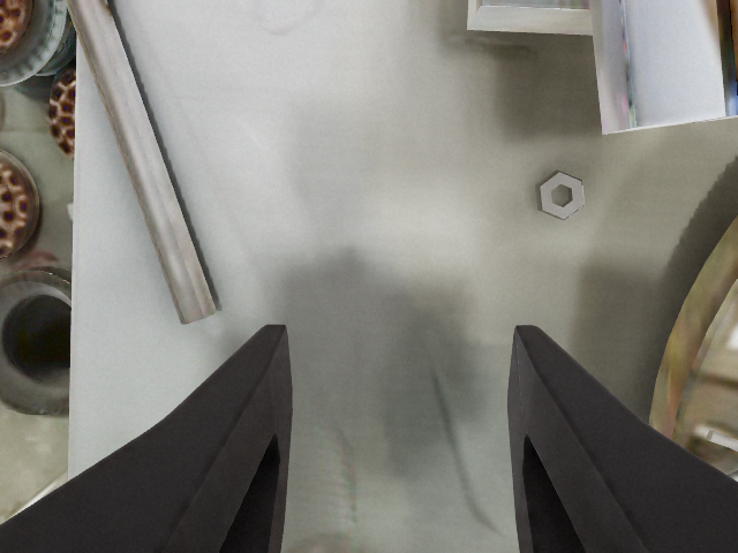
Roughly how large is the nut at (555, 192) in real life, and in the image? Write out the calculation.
True size: about 1.1 cm
Edges: (535, 184), (584, 205)
Apparent size = sqrt((584 - 535)^2 + (205 - 184)^2) = 53 px
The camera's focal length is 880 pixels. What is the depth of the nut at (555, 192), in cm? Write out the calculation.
Depth = focal length * true size / apparent size = 880 * 1.1 / 53 = 18.3 cm
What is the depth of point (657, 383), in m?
0.164
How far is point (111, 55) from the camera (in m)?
0.173
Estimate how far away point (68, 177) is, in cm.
100.1
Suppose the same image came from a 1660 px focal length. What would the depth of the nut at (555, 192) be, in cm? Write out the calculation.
Depth = focal length * true size / apparent size = 1660 * 1.1 / 53 = 34.5 cm
